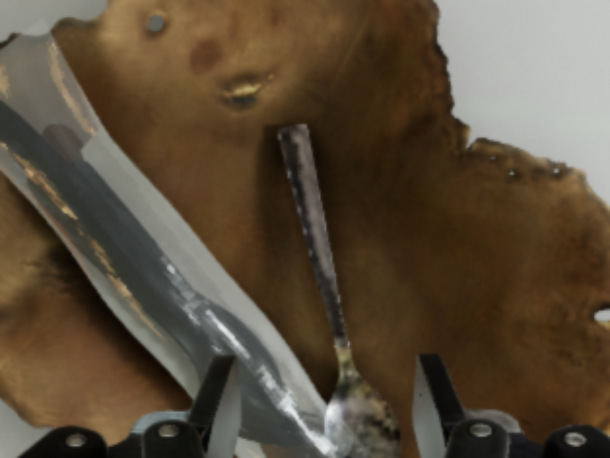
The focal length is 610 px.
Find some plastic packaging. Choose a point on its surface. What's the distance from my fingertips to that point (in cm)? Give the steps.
Where the fingertips would meet: pixel (326, 381), depth ≈ 16.1 cm
Plastic packaging: pixel (57, 175), depth ≈ 18.8 cm
Forward = object depth − fingertip depth = 18.8 − 16.1 = 2.7 cm
Right of the fingertips ≈ -9.0 cm
Down from the fingertips ≈ -5.9 cm
Total distance = √(forward² + right² + down²) = √(2.7² + (-9.0)² + (-5.9)²) = 11.1 cm
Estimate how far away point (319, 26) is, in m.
0.224
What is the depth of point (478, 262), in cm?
24.8
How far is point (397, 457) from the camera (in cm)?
25.3
